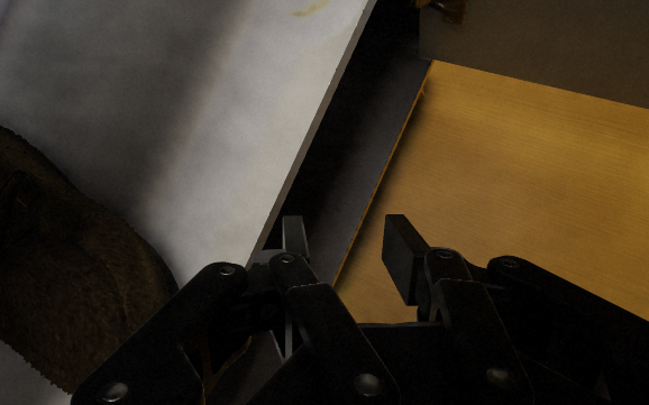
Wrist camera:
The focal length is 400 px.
Depth ordering question: the brown fuzzy shoe at pixel column 9, row 230 in front of point column 354, row 5 relative to the camera? Yes or no?
yes

What's the range from the camera to point column 226, row 66? (in meters)
roughly 0.267 meters

Straight-line distance, the brown fuzzy shoe at pixel column 9, row 230 to point column 356, row 358? (in meters)
roughly 0.199 meters

Can you tell if point column 311, row 218 is closer to the camera than point column 433, row 220? Yes or no?
yes

Distance from camera: which is greater, point column 137, row 357 or point column 274, row 240?
point column 274, row 240

Kindly provide the distance between point column 433, row 220 and point column 137, row 357. (in meters)
roughly 0.496 meters

does the camera sit more than 0.05 meters from point column 356, row 358
Yes or no?
yes

